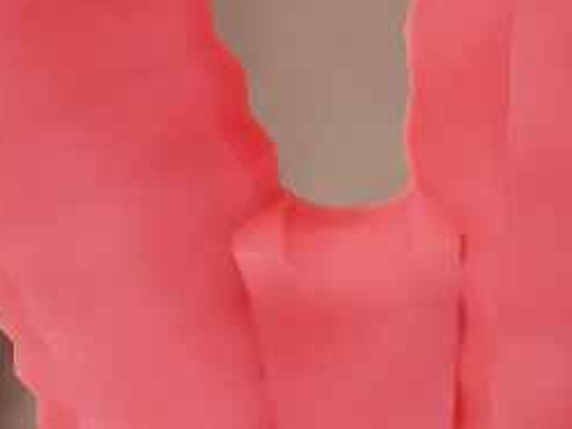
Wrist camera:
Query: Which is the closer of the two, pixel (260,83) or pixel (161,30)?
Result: Pixel (161,30) is nearer.
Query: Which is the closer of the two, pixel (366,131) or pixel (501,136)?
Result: Pixel (501,136) is nearer.
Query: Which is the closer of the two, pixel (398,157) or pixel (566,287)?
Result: Pixel (566,287) is nearer.
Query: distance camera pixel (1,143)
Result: Somewhere near 52 mm.
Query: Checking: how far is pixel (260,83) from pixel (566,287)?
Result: About 138 mm, straight-line.
